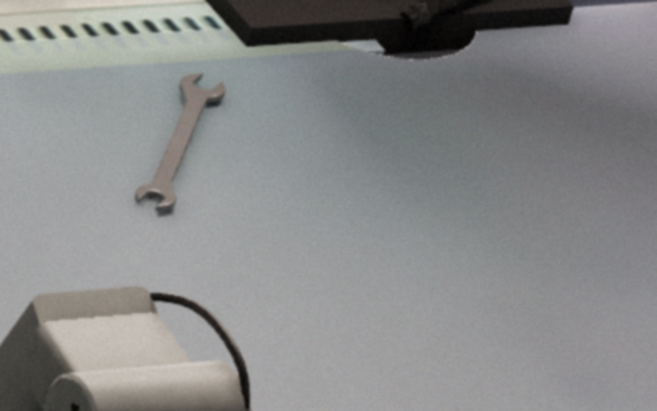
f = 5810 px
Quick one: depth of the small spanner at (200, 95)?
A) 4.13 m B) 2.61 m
B

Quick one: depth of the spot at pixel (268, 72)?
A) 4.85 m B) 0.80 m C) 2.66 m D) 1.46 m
C

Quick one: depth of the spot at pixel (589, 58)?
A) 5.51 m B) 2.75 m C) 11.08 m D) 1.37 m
B

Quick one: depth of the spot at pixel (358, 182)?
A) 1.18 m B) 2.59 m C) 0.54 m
B

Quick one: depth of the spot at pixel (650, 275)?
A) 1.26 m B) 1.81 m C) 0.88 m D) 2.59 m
D

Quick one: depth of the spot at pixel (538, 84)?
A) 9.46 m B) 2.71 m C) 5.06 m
B

